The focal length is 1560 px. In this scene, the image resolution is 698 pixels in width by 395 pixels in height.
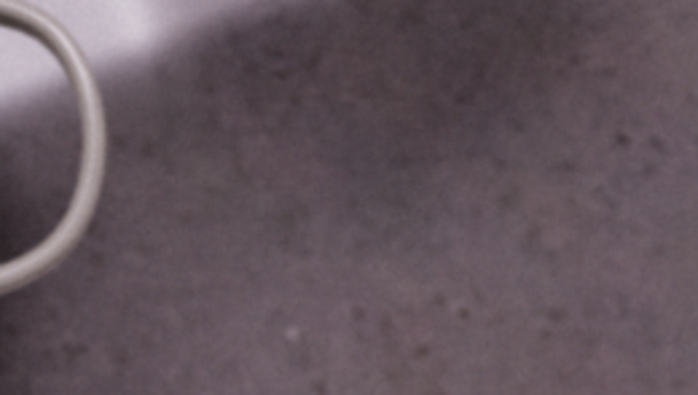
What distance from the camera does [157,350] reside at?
0.464 meters

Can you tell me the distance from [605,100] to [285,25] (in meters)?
0.102

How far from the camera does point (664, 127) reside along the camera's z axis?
19.50 inches

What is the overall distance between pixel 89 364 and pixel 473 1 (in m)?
0.163

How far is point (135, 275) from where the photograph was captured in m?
0.466

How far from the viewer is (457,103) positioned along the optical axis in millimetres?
487

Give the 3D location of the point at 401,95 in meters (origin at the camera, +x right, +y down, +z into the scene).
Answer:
(0.016, -0.032, 0.484)

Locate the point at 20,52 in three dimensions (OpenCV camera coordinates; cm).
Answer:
(-10.0, -4.4, 46.9)

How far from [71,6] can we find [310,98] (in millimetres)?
79

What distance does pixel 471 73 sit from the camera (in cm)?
48.8

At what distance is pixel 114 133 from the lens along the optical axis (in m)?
0.470

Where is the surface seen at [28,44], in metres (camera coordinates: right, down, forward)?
(-0.098, -0.047, 0.469)

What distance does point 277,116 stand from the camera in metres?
0.478

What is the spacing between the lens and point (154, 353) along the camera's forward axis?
46.4 cm

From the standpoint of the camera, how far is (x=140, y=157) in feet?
1.543
